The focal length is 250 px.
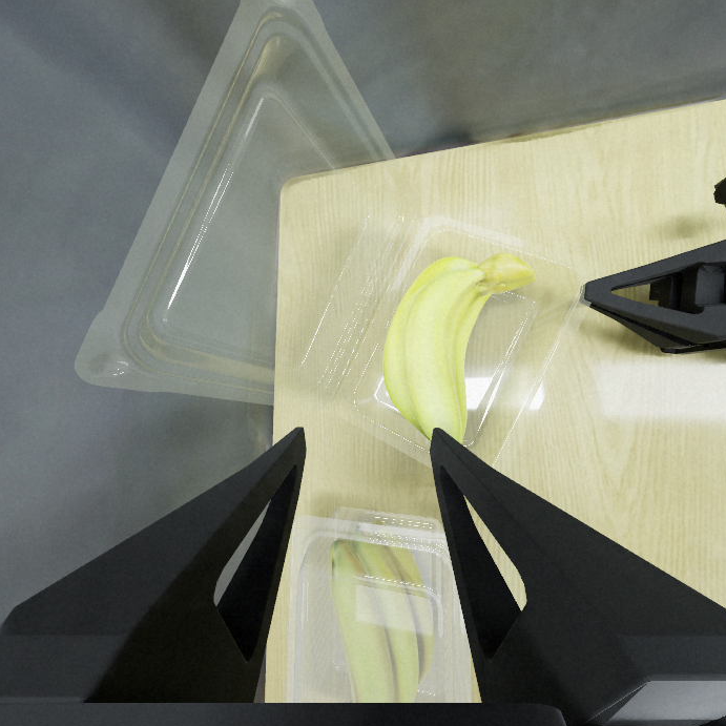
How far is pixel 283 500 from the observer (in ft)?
0.30

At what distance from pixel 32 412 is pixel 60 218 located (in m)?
0.12

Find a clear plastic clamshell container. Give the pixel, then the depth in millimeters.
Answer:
(283,313), 203 millimeters

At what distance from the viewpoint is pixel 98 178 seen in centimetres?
17.7

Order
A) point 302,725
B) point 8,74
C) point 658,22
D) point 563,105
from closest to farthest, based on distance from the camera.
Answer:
1. point 302,725
2. point 8,74
3. point 658,22
4. point 563,105

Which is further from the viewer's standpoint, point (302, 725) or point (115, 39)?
point (115, 39)

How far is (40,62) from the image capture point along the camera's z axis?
0.15m

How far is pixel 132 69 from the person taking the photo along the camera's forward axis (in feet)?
0.60

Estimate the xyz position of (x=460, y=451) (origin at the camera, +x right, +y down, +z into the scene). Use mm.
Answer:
(33, 28, 82)

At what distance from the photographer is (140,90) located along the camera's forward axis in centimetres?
19.1

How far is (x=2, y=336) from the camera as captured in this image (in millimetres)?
145

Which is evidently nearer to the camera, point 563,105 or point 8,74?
point 8,74

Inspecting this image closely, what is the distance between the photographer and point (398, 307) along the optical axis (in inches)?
9.24

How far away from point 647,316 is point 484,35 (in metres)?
0.24

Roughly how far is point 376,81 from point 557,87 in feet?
0.53

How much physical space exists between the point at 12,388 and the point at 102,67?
215 mm

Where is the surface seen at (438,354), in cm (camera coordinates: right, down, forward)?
(6.1, -0.7, 19.3)

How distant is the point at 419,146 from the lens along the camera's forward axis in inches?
11.58
